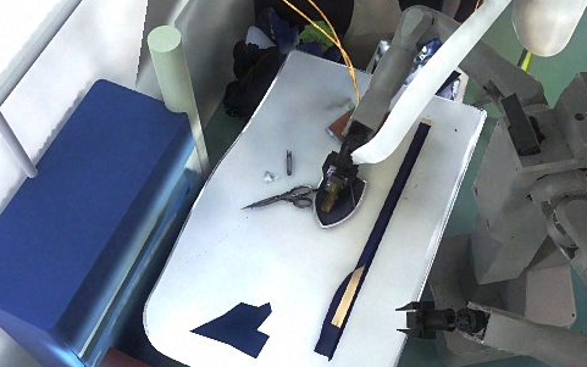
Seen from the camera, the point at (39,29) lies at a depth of 2.25 meters.
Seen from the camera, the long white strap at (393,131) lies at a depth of 2.03 meters.
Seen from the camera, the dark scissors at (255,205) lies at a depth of 2.72 meters.
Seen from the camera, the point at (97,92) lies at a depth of 2.58 meters.
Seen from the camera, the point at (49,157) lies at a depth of 2.45 meters.
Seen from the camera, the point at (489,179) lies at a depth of 2.34 meters.
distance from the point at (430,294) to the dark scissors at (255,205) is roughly 0.92 meters
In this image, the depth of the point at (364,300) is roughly 2.55 meters.
